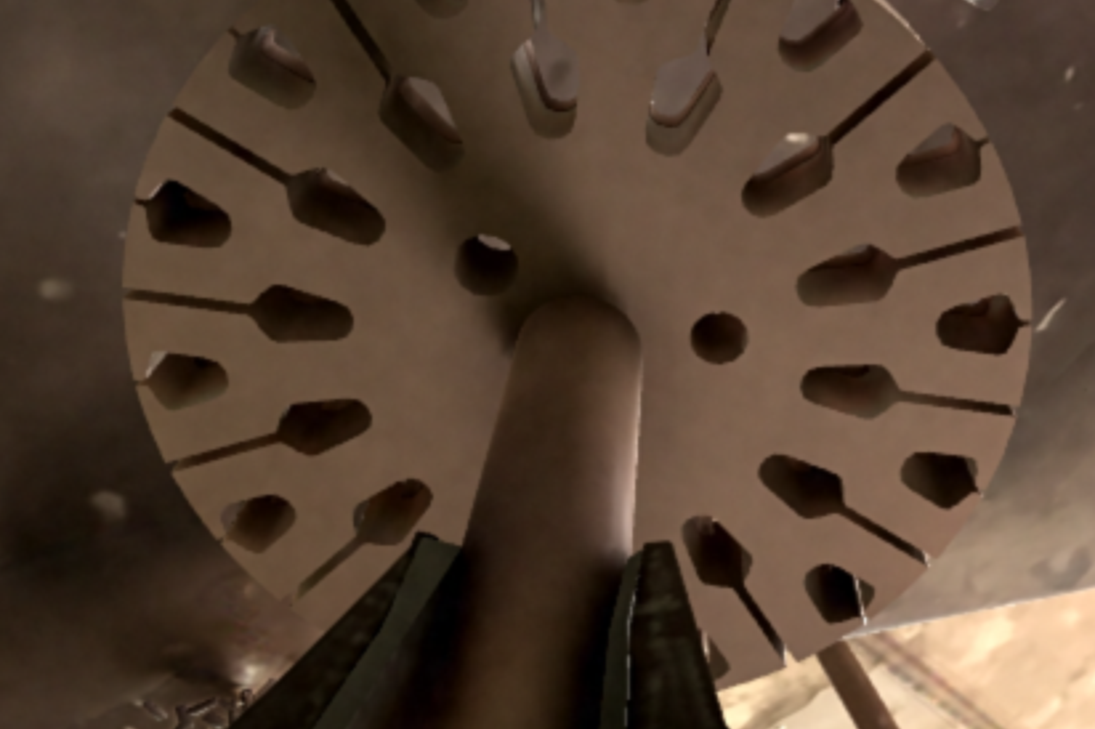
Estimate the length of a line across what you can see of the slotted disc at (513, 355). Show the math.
Actual span ≈ 12.8 cm
Opposite edges: (223, 539), (950, 79)
Apparent span = √((950 - 223)² + (539 - 79)²) = 860 px
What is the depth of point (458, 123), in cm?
15.7
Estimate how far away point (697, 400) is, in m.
0.172
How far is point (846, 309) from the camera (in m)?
0.167
